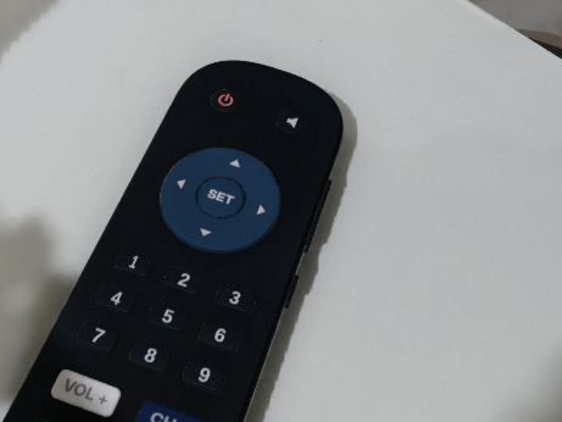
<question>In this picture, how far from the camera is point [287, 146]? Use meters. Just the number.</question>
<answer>0.18</answer>
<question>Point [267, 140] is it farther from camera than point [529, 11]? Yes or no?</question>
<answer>no</answer>
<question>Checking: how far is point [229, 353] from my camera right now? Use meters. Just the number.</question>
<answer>0.15</answer>
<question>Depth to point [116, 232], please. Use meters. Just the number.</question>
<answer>0.16</answer>
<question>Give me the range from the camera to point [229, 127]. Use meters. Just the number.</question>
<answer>0.18</answer>
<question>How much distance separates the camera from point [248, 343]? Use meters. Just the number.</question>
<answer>0.15</answer>
